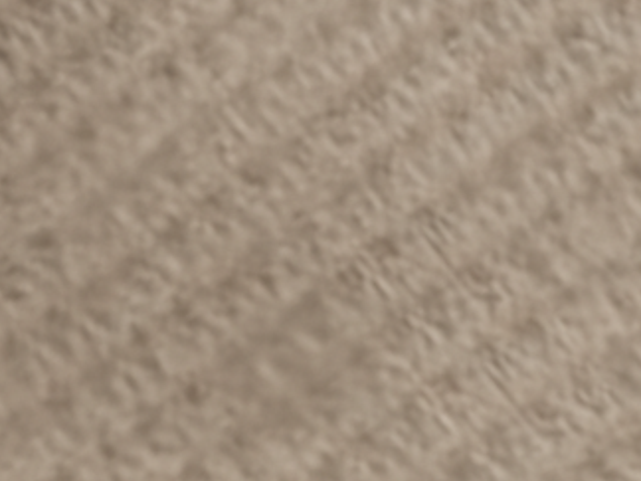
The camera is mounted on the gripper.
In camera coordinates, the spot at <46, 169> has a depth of 0.212 meters.
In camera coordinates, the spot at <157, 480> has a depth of 0.209 meters.
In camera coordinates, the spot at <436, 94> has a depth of 0.214 meters.
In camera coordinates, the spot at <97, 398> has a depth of 0.210 meters.
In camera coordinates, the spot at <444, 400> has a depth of 0.210 meters.
